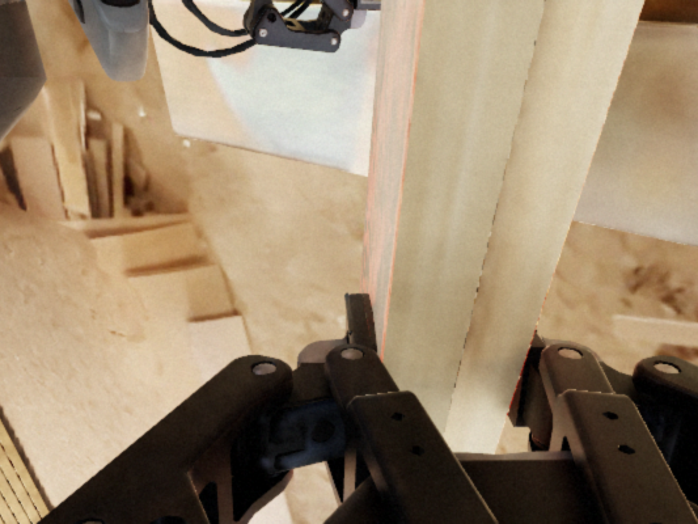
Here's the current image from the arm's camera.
How far does point (422, 220) lie from the point of view of this shot?
(A) 100 mm
(B) 64 mm
(C) 158 mm
(D) 40 mm
-> (A) 100 mm
Give me the depth of point (557, 490).
(A) 142 mm
(B) 364 mm
(C) 227 mm
(D) 89 mm
-> (D) 89 mm
Along the viewing direction, how far away is point (563, 159)?
(A) 150 mm
(B) 329 mm
(C) 222 mm
(D) 101 mm
-> (D) 101 mm
Tell me the distance between point (559, 149) and point (618, 112).
(A) 775 mm
(B) 305 mm
(C) 486 mm
-> (B) 305 mm
If I'm looking through this camera, how far away is point (669, 87)?
(A) 341 mm
(B) 503 mm
-> (A) 341 mm
depth from camera for point (644, 98)
(A) 998 mm
(B) 352 mm
(C) 498 mm
(D) 705 mm
-> (B) 352 mm
